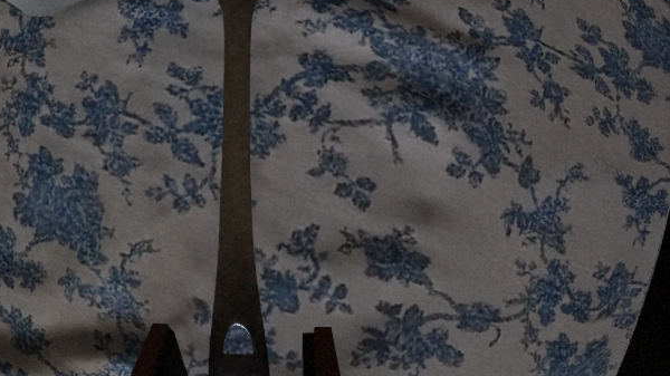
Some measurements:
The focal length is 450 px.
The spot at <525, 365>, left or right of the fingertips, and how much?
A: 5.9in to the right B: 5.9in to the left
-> A
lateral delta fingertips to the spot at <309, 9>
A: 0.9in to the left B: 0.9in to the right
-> B
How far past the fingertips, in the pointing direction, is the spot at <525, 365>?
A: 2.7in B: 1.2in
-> A
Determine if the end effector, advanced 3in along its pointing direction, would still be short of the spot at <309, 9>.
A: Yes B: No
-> A
